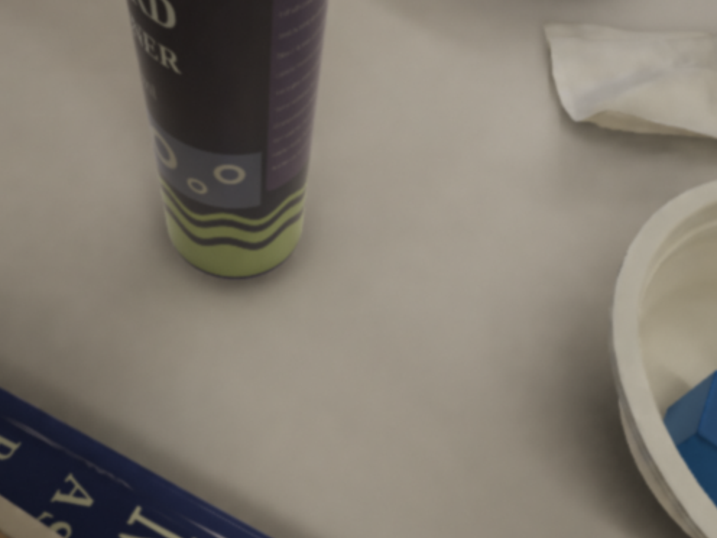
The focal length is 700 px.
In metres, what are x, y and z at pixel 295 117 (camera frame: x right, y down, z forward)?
(-0.018, -0.042, 0.197)

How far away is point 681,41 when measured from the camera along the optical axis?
0.36 m

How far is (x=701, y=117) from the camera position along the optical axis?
32.8cm

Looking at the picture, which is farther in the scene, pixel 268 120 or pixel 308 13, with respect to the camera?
pixel 268 120

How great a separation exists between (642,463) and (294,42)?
0.17 meters

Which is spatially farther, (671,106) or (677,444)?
(671,106)

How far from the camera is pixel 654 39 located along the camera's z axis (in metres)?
0.36

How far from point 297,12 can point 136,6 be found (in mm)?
38

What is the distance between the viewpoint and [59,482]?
6.94 inches

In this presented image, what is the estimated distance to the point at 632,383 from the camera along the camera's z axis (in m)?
0.20

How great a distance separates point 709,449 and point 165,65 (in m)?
0.19

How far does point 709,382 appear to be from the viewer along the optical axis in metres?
0.23

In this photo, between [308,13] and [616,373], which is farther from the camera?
[616,373]

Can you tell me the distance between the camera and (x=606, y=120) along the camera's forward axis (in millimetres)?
303

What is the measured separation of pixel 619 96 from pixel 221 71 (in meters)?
0.22

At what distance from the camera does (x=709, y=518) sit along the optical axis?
17.7 centimetres

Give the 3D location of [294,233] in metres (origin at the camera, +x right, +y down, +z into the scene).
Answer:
(-0.023, -0.013, 0.256)
